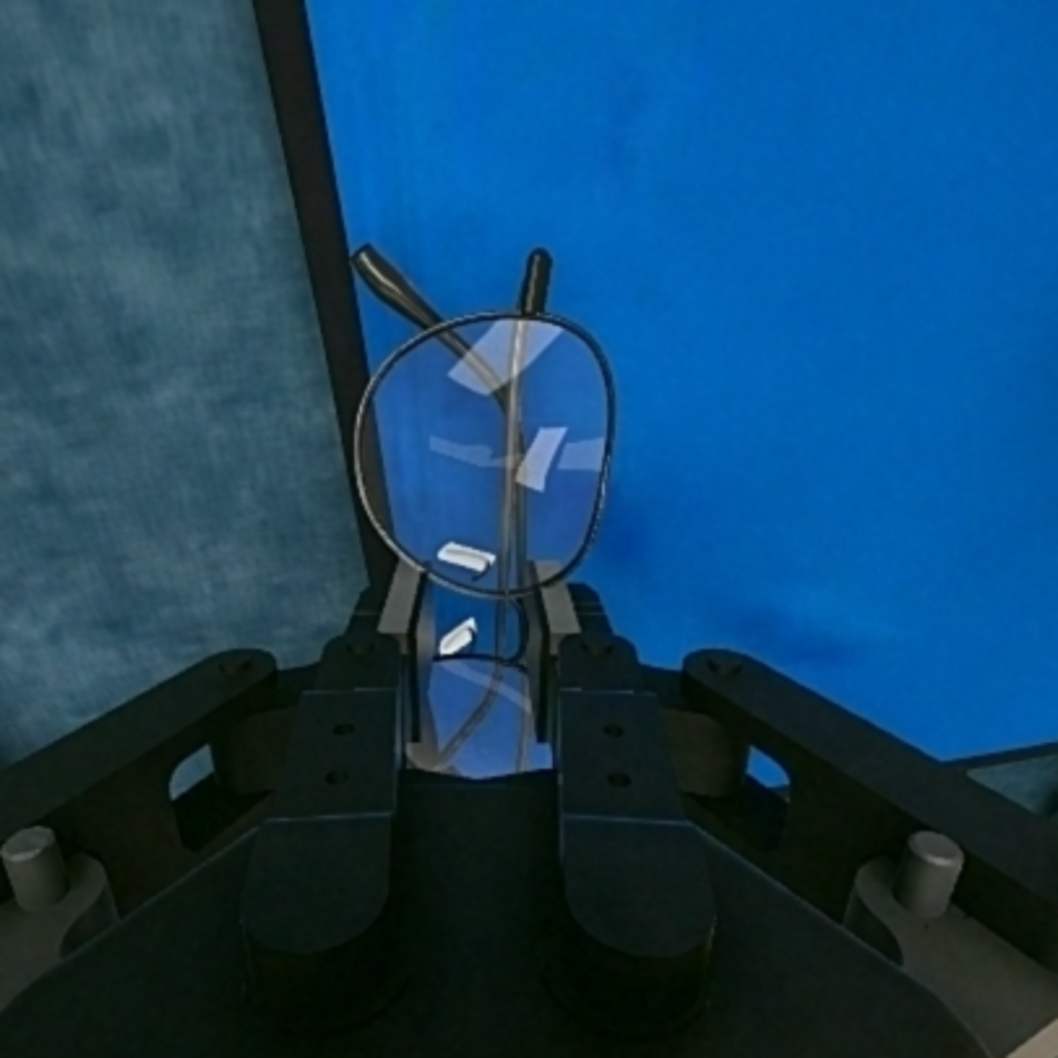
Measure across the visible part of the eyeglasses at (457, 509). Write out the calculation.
Physical size ≈ 4.6 cm
Edges: (367, 512), (601, 506)
Size in pixels = sqrt((601 - 367)^2 + (512 - 506)^2) = 234 px
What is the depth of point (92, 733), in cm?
9.4
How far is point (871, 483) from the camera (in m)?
0.200
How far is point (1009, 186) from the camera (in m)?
0.159
